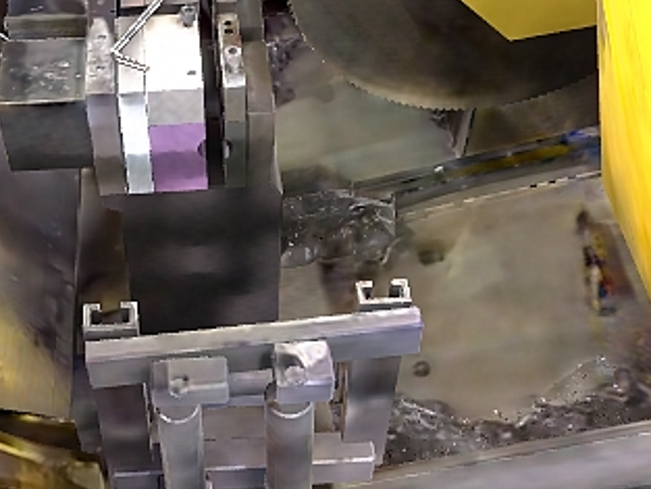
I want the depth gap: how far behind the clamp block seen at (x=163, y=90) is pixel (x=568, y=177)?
Approximately 344 mm.
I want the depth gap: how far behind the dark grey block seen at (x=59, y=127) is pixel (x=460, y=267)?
Approximately 274 mm.
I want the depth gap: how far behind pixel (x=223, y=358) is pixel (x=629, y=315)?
Approximately 450 mm.
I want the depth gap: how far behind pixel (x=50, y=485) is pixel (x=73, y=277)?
Approximately 244 mm.
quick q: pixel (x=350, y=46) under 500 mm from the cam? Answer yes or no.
No
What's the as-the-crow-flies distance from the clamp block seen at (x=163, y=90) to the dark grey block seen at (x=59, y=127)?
~115 mm
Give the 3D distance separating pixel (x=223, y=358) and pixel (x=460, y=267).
Straight line: 577 mm.
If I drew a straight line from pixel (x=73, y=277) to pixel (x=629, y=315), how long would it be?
Roughly 672 mm.
